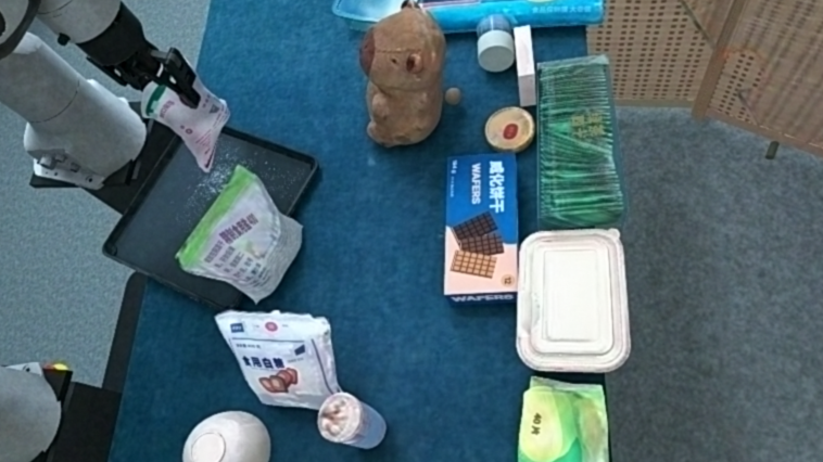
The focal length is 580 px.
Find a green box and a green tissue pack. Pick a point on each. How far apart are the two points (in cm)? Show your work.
Green box: pixel (589, 192), depth ≈ 73.9 cm
Green tissue pack: pixel (548, 441), depth ≈ 68.2 cm
Difference in the image plane ≈ 31.3 cm
Depth difference = 73.9 − 68.2 = 5.7 cm
Straight-line distance = √(difference in the image plane² + depth difference²) = √(31.3² + 5.7²) = 31.8 cm
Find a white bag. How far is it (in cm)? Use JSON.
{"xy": [299, 368], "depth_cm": 71.1}
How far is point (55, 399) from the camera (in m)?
0.877
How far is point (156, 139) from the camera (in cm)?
105.9
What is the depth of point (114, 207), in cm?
113.8
